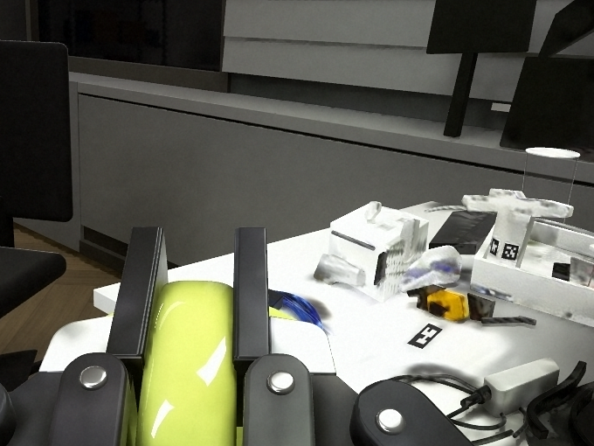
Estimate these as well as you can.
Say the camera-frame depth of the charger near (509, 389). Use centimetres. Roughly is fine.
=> 59 centimeters.
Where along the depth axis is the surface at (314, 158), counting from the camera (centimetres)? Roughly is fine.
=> 207 centimeters.
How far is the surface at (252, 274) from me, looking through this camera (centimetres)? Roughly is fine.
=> 13 centimeters.
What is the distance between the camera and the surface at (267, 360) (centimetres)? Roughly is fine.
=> 11 centimeters.
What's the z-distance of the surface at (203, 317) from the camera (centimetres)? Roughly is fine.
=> 13 centimeters.
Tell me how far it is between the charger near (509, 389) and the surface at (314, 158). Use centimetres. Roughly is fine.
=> 153 centimeters.
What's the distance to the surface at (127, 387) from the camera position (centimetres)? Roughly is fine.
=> 11 centimeters.
